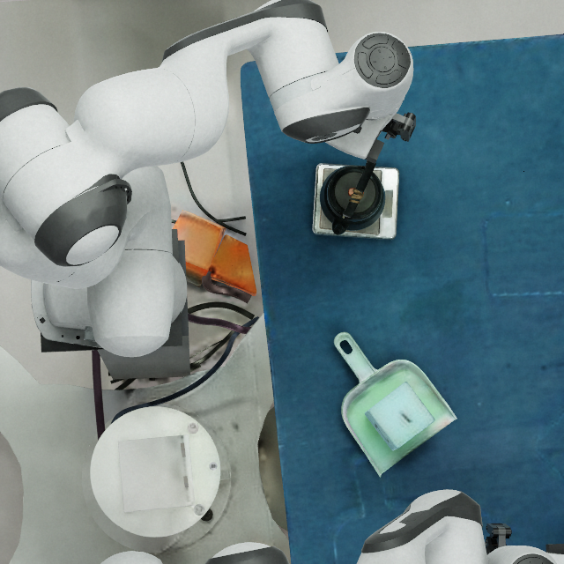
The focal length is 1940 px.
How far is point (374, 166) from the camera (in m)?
2.712
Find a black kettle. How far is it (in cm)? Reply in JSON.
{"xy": [331, 211], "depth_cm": 277.5}
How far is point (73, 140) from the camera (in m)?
2.134
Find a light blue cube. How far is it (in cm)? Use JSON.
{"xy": [395, 418], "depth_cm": 272.6}
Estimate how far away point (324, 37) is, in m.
2.380
